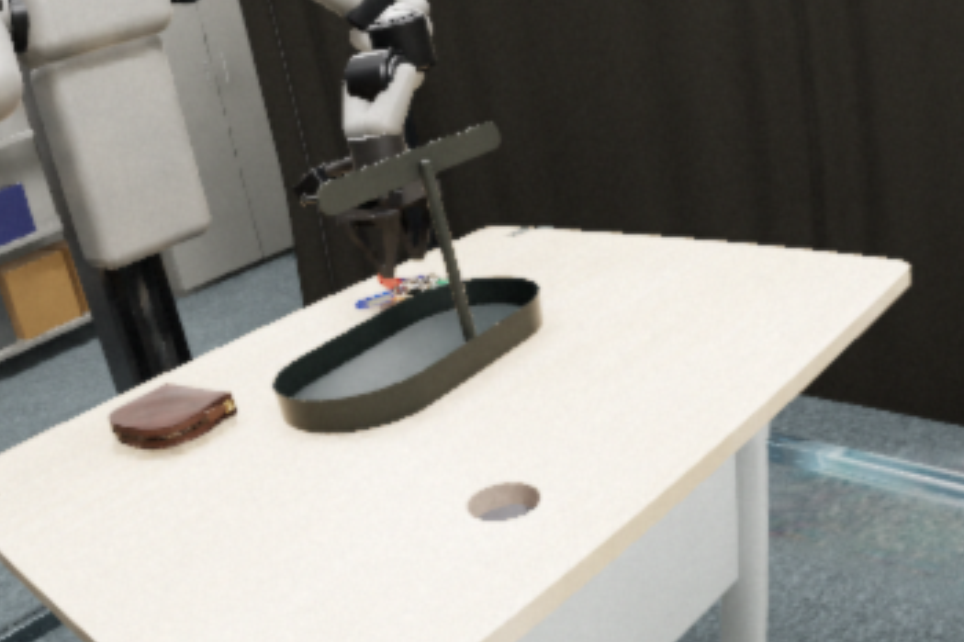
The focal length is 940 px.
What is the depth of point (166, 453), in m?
0.80
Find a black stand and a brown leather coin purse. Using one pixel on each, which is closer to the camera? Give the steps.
Black stand: pixel (436, 329), depth ≈ 91.7 cm
Brown leather coin purse: pixel (136, 428), depth ≈ 79.6 cm
Comparison: 79.6 < 91.7
Answer: brown leather coin purse
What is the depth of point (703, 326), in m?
0.78
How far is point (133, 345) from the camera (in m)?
1.32
